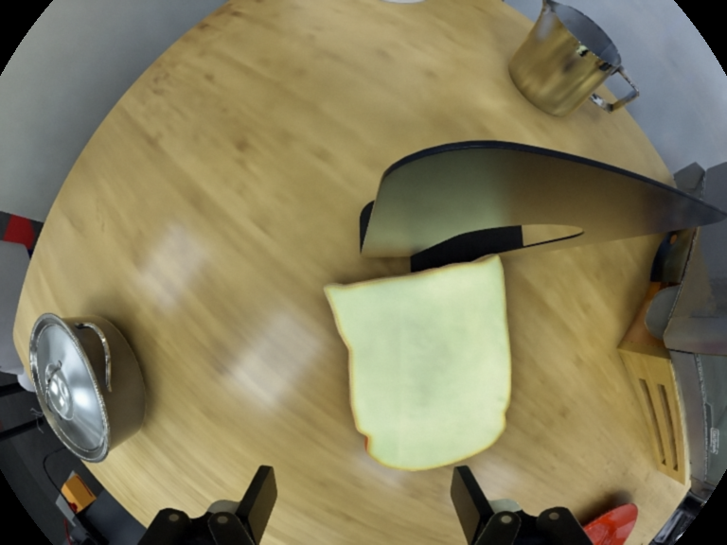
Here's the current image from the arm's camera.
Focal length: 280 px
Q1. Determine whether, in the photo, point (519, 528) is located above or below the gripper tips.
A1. Below

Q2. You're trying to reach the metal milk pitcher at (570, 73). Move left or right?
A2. Right

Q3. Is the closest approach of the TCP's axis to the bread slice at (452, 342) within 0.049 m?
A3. No

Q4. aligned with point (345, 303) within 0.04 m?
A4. No

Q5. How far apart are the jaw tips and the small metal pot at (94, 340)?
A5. Around 0.201 m

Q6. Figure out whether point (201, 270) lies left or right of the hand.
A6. Left

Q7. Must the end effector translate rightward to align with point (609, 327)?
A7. Yes

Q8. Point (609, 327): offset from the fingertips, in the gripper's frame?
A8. Right by 0.220 m / up by 0.054 m / forward by 0.062 m

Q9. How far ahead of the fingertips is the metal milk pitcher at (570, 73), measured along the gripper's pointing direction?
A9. Around 0.010 m

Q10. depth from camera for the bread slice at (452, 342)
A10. Around 0.156 m

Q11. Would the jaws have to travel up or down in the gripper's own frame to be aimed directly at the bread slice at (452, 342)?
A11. Up

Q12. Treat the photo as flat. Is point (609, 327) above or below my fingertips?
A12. Above

